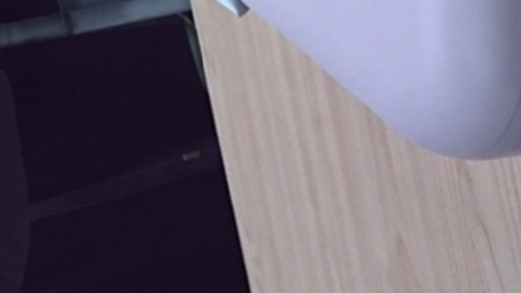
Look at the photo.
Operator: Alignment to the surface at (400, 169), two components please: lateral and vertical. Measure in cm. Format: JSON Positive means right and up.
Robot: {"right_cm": 2.1, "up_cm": -20.4}
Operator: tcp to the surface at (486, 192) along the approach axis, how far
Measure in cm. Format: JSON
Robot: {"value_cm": 28.3}
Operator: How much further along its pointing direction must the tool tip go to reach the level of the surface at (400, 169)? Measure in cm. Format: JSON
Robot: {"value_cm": 33.1}
